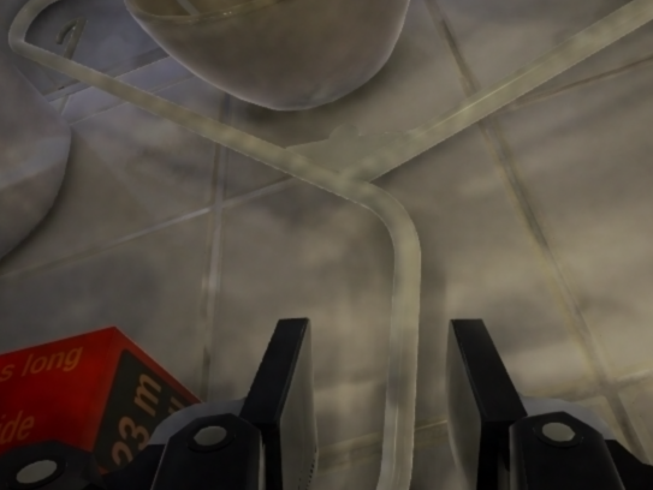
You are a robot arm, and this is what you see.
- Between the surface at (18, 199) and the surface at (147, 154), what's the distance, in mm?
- A string stretched from the surface at (18, 199) to the surface at (147, 154) would measure 58 millimeters.
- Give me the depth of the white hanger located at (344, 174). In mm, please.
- Seen from the camera, the white hanger located at (344, 174) lies at a depth of 164 millimeters.
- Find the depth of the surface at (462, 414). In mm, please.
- The distance between the lens and the surface at (462, 414) is 91 millimeters.
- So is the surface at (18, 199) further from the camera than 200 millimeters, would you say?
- yes
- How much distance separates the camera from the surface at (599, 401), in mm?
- The surface at (599, 401) has a depth from the camera of 134 millimeters.
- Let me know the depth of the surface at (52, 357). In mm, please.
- Looking through the camera, the surface at (52, 357) is about 136 millimeters away.
